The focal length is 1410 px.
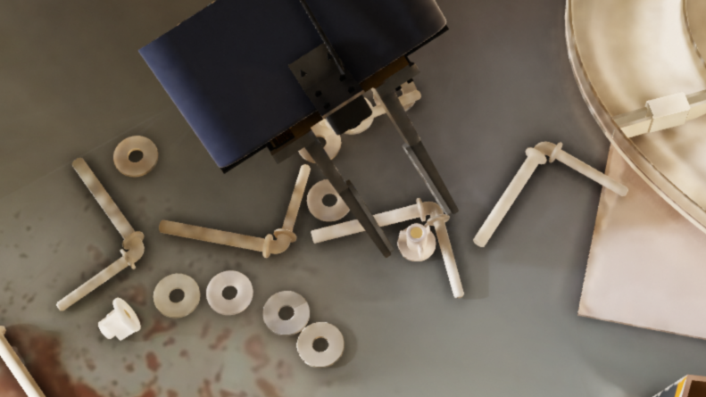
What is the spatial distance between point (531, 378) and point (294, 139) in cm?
20.2

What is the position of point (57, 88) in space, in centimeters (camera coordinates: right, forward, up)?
(-19.6, 94.0, 7.3)

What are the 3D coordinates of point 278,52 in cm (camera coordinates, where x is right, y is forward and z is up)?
(-4.2, 79.8, 8.3)

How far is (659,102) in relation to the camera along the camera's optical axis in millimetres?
876

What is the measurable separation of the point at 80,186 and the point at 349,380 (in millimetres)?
218

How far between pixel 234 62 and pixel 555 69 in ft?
0.791

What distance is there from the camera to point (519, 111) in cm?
91.7

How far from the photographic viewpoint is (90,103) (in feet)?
3.065

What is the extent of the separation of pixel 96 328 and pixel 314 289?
0.446 feet

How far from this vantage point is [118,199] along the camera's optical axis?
90.4 centimetres

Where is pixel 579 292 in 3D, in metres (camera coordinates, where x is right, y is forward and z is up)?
(0.140, 0.864, -0.058)

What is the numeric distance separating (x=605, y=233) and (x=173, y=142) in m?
0.284

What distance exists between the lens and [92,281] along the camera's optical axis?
871mm

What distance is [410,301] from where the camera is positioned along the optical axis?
866mm

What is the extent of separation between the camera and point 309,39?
0.799m

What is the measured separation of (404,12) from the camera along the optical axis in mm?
802

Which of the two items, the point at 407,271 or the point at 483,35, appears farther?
the point at 483,35

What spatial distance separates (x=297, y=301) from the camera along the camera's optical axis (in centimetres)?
86.6

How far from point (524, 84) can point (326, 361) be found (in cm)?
23.0

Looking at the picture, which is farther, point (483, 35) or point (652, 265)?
point (483, 35)

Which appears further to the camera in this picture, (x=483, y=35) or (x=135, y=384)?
(x=483, y=35)
